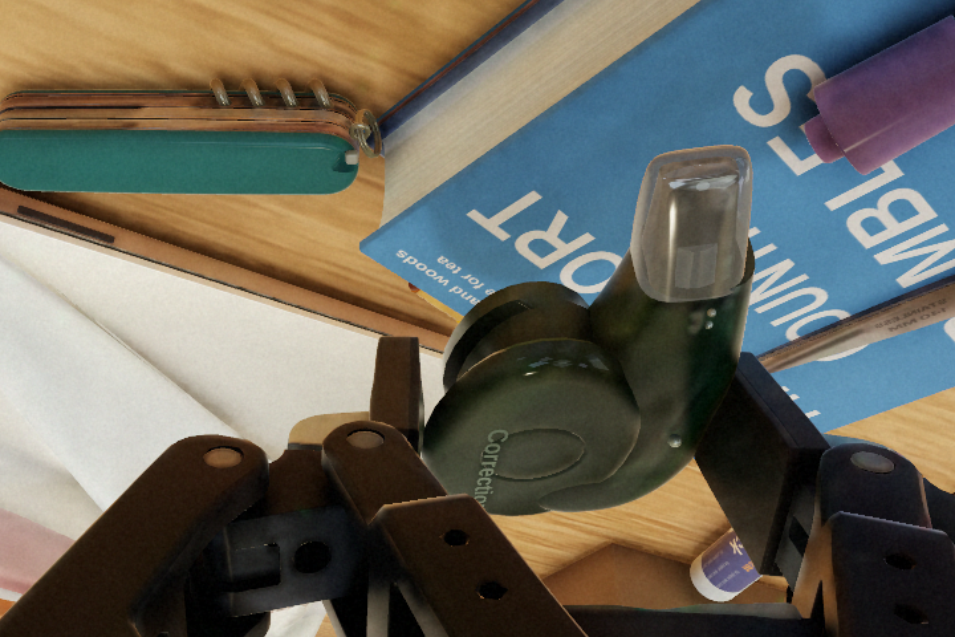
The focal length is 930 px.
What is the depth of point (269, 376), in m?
0.289
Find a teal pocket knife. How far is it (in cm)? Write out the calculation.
Location: (137, 121)
Opposite edges: (182, 90), (182, 193)
Size in the image = 193 - 90 = 103 px
True size ≈ 2.4 cm
Depth = focal length · true size / size in the image = 930 · 2.4 / 103 = 21.7 cm
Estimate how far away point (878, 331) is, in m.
0.225
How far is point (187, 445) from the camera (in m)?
0.121
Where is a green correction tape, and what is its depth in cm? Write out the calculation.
Location: (637, 389)
Opposite edges: (444, 393), (735, 368)
Size in the image = √((735 - 444)² + (393 - 368)²) = 292 px
True size ≈ 4.4 cm
Depth = focal length · true size / size in the image = 930 · 4.4 / 292 = 14.0 cm
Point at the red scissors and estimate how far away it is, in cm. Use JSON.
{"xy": [922, 307], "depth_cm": 21.7}
